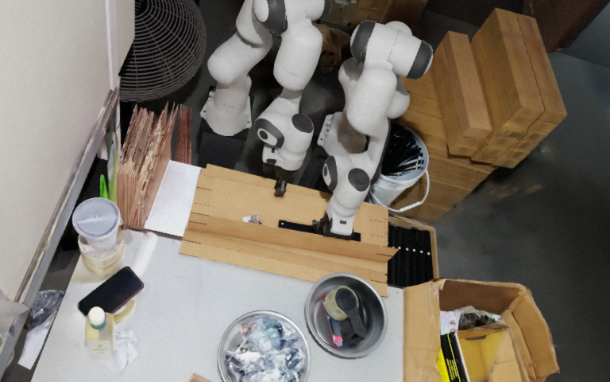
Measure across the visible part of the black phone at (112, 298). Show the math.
Physical size ≈ 8.4 cm
Edge pixels: (101, 284), (119, 308)
Size in the image = √((119 - 101)² + (308 - 284)²) = 30 px
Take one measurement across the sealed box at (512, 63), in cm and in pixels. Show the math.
Physical size ≈ 11.5 cm
Edge pixels: (500, 68), (528, 59)
Size in the image = √((528 - 500)² + (68 - 59)²) = 29 px
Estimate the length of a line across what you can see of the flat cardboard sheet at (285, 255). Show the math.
Physical size ≈ 66.7 cm
Edge pixels: (184, 234), (385, 277)
Size in the image = √((385 - 184)² + (277 - 234)²) = 206 px
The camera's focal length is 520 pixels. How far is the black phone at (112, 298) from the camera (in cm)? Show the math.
Distance from the camera = focal length × physical size / size in the image = 520 × 8.4 / 30 = 145.6 cm
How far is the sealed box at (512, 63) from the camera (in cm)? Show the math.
Distance from the camera = focal length × physical size / size in the image = 520 × 11.5 / 29 = 206.2 cm
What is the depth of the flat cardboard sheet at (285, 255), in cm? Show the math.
Distance from the camera = focal length × physical size / size in the image = 520 × 66.7 / 206 = 168.4 cm
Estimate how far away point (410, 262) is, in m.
2.107
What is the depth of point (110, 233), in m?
1.280
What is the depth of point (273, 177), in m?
2.814
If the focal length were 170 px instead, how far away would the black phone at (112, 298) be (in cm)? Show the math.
Distance from the camera = focal length × physical size / size in the image = 170 × 8.4 / 30 = 47.6 cm
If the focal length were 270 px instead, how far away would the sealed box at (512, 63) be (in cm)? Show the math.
Distance from the camera = focal length × physical size / size in the image = 270 × 11.5 / 29 = 107.1 cm
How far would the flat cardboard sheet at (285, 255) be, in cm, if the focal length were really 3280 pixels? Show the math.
Distance from the camera = focal length × physical size / size in the image = 3280 × 66.7 / 206 = 1062.0 cm
